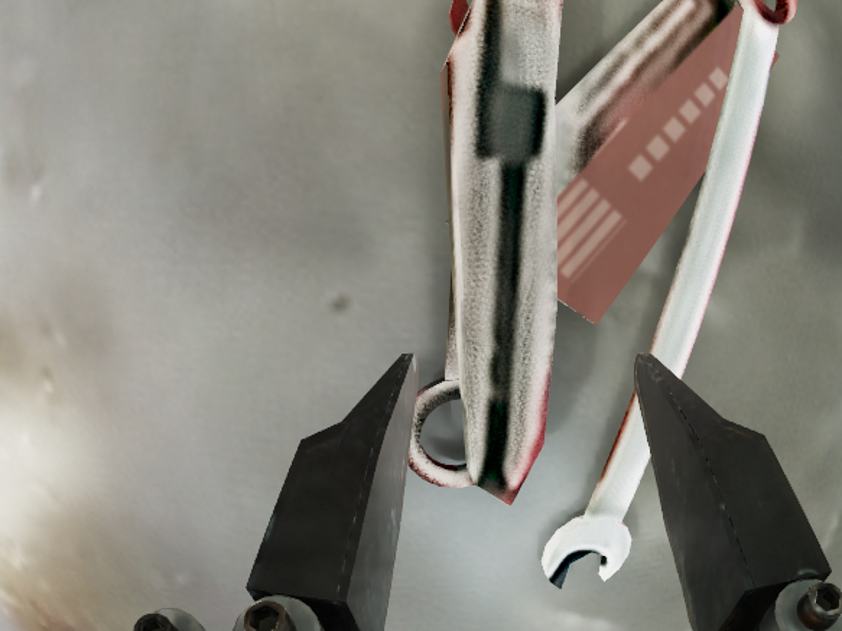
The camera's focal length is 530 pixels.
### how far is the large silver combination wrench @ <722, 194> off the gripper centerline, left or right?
Right: 6.0 cm

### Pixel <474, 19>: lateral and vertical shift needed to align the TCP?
Left: 1.1 cm; up: 6.6 cm

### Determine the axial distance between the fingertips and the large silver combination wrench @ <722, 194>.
5.3 cm

